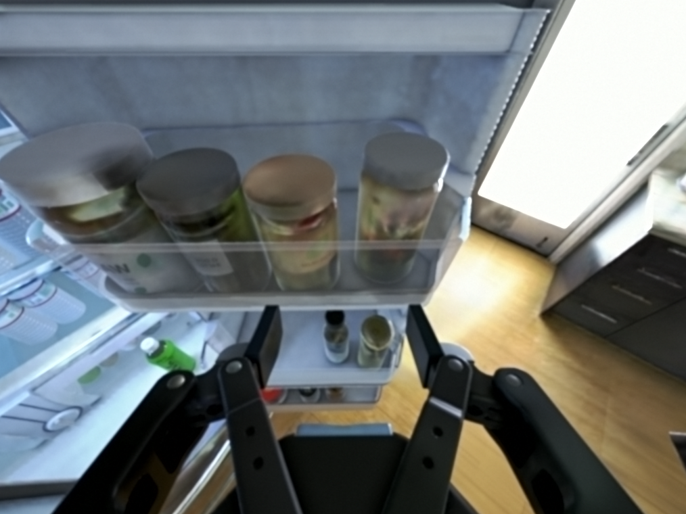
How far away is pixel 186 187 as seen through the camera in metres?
0.16

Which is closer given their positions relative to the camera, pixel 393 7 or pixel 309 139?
pixel 393 7

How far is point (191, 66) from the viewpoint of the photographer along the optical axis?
24.8cm

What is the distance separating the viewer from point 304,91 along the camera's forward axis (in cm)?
27.3

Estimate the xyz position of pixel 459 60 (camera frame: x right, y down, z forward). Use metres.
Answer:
(0.097, -0.165, 0.214)

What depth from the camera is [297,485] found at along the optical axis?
6.6 cm

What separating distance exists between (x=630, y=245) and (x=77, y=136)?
202.7cm

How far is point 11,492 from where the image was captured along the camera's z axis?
1.469 ft

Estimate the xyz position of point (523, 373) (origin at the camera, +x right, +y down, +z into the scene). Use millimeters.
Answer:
(66, 43, 93)

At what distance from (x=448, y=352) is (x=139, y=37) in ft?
0.83

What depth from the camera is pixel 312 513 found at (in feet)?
0.20

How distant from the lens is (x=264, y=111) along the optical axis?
0.934ft

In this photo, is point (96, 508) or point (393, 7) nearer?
point (96, 508)

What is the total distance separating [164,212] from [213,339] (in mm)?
351

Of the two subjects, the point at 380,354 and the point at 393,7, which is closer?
the point at 393,7

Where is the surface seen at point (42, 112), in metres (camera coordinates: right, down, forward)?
(-0.238, -0.114, 0.202)

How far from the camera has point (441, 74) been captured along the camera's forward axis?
24.1cm

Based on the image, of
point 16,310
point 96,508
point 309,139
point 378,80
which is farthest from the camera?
point 16,310

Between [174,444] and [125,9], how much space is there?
8.96 inches

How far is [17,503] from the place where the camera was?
452mm

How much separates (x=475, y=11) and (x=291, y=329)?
0.53 meters

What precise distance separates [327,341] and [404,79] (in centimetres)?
37.2

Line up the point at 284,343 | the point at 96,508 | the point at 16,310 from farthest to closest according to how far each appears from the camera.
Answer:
1. the point at 16,310
2. the point at 284,343
3. the point at 96,508
